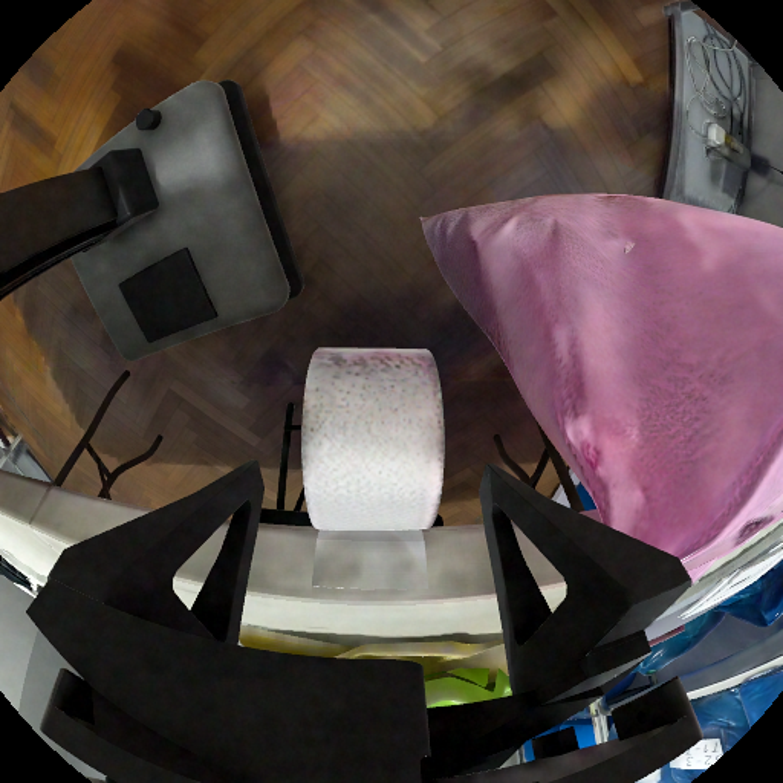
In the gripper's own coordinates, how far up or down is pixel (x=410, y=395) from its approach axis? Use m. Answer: 0.025 up
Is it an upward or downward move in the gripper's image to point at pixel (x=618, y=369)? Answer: up
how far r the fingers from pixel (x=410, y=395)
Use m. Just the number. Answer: 0.032
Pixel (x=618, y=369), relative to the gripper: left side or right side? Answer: right
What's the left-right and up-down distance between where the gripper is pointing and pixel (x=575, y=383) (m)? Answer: 0.106 right and 0.010 up
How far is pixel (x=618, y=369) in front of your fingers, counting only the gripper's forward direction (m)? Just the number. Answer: 0.045
